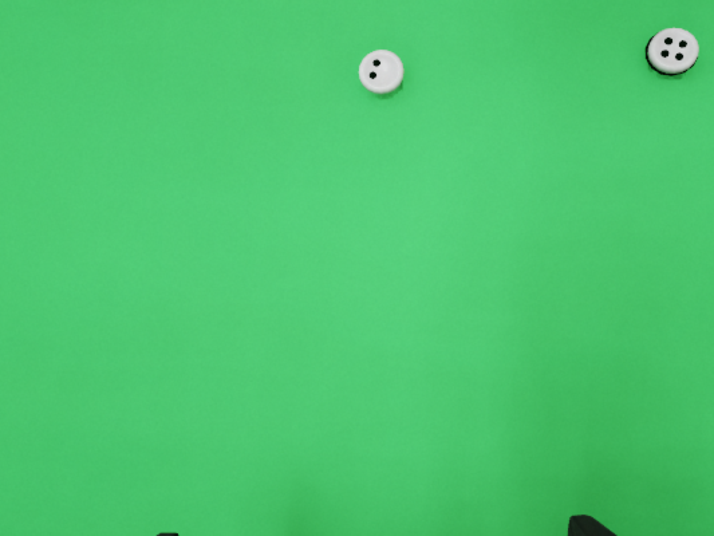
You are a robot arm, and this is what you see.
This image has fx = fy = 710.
Input: Estimate how far from the lens the spot at (509, 66) is. Give it in millimeters.
Output: 159
Input: Estimate how far from the lens the spot at (615, 219) is. Give it in millimeters.
Output: 149
Input: Estimate how far from the lens the spot at (52, 74) is. Give it in millimeters.
Output: 167
Input: Estimate how far from the lens the spot at (417, 131) is. Give it in millimeters.
Output: 159
Input: Estimate how far from the lens the spot at (296, 98) is. Give it in millimeters.
Output: 163
Input: Estimate how far from the lens the spot at (575, 229) is. Give it in millimeters.
Output: 151
